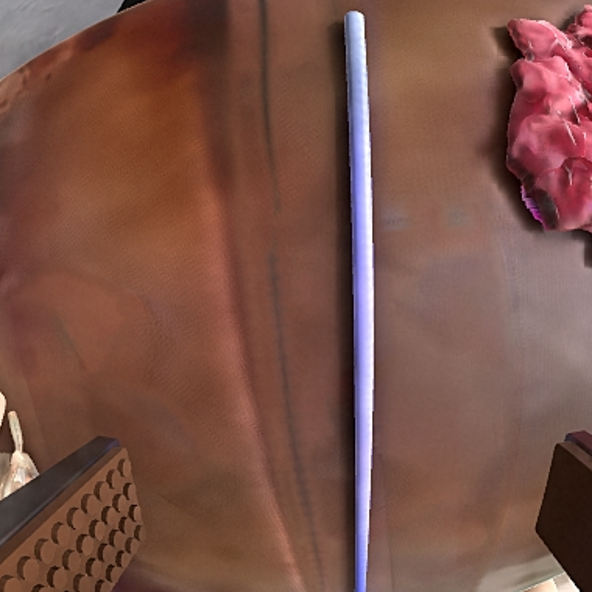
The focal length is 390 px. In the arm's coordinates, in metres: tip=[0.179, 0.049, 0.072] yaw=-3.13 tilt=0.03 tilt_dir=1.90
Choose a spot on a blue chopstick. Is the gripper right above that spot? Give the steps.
Blue chopstick: at (362, 147)
Going straight down, the gripper lands at: (335, 373)
Error right in the image ~ 0.009 m
Error up in the image ~ 0.077 m
Image right, in the arm's axes = (cos(yaw), sin(yaw)) = (cos(-3.13), sin(-3.13)) = (-1.000, -0.012)
Image up, in the arm's axes = (-sin(yaw), cos(yaw)) = (0.012, -1.000)
Move = error right * image right + error up * image up = 0.009 * (-1.000, -0.012) + 0.077 * (0.012, -1.000) = (-0.008, -0.077) m
Target = tip + move = (0.179, 0.049) + (-0.008, -0.077) = (0.171, -0.028) m
Distance to move = sqrt((-0.008)**2 + (-0.077)**2) = 0.077 m
Lined up (within 0.02 m)? 0.077 >= 0.02, so no
